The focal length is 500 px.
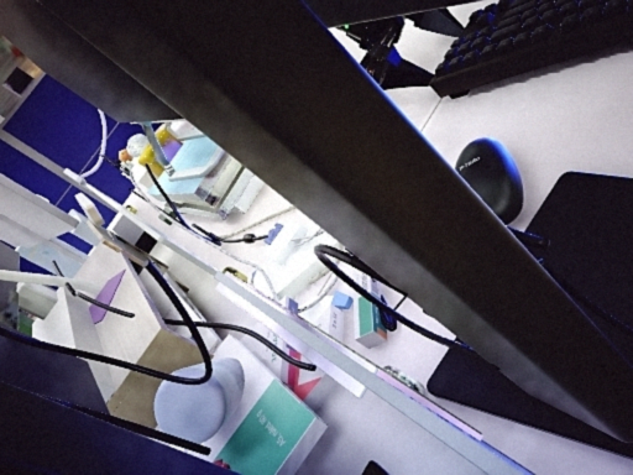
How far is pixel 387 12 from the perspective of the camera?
20.1 cm

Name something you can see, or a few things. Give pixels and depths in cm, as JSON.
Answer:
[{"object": "white video adapter", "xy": [291, 230], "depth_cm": 63.3}, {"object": "black cable", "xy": [352, 260], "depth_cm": 26.3}]

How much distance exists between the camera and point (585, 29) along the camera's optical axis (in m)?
0.45

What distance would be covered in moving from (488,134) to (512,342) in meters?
0.36

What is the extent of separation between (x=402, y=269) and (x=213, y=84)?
0.11 m

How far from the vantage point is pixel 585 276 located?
0.35m

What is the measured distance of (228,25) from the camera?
0.400 ft

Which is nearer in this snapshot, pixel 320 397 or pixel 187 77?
pixel 187 77

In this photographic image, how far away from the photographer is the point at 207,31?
0.12 meters

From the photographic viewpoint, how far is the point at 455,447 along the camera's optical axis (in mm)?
177

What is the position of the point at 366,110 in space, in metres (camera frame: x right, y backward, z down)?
(0.015, -0.146, -0.037)

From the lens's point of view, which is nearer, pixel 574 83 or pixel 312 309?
pixel 574 83

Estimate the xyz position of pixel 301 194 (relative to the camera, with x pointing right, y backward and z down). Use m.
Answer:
(-0.006, -0.186, -0.016)

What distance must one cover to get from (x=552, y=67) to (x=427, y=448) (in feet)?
1.27

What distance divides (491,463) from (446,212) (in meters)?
0.08

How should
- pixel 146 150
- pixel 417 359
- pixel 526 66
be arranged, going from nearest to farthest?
pixel 417 359 → pixel 526 66 → pixel 146 150

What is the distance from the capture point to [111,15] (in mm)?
128

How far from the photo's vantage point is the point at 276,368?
48.7 cm
